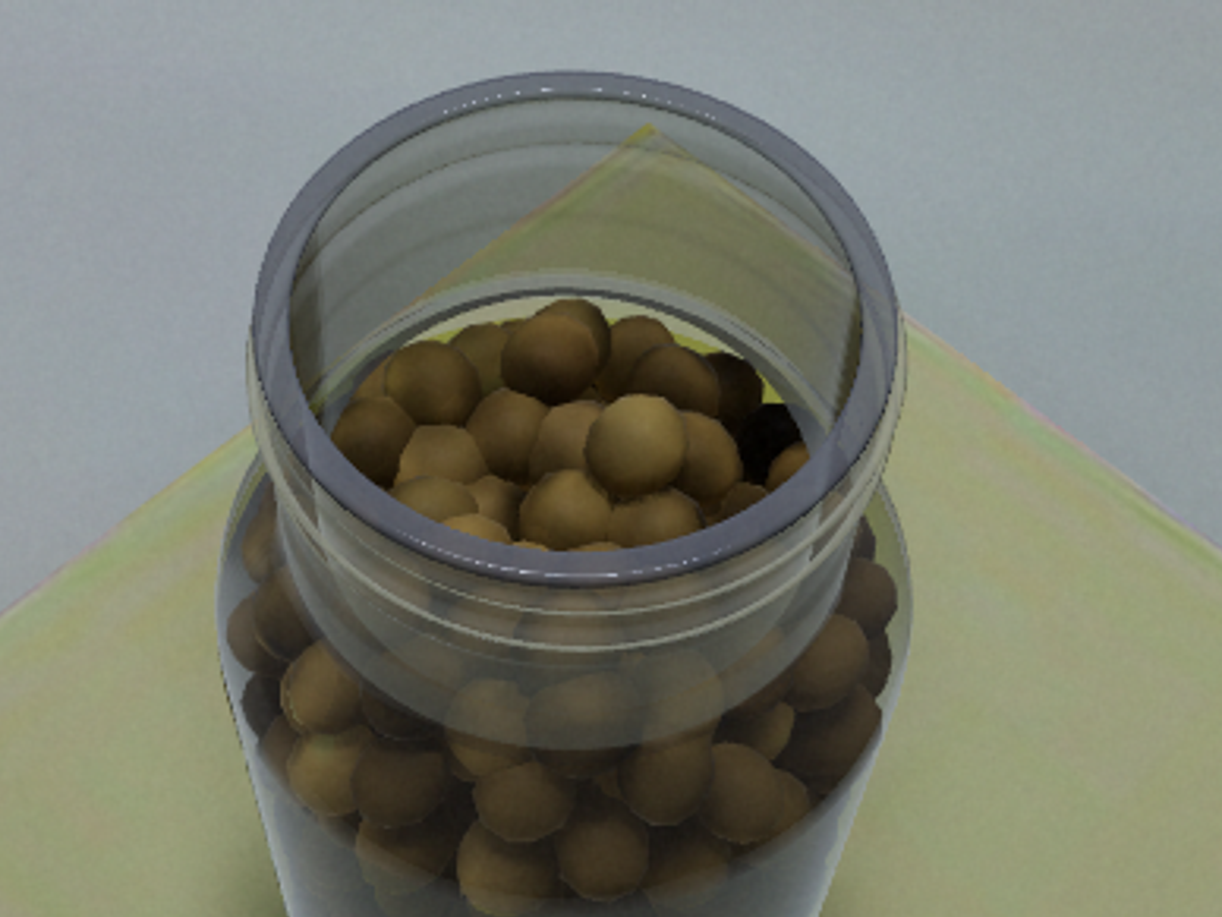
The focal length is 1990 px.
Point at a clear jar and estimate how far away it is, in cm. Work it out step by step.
Position in the image: (612, 893)
Edge pixels: (214, 606), (913, 606)
Span in the image = 913 - 214 = 699 px
True span ≈ 4.5 cm
Distance = focal length * true span / span in the image = 1990 * 4.5 / 699 = 12.8 cm
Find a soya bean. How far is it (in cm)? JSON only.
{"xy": [508, 420], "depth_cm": 13.0}
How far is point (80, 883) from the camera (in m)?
0.185
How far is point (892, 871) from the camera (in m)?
0.186
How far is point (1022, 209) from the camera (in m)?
0.226
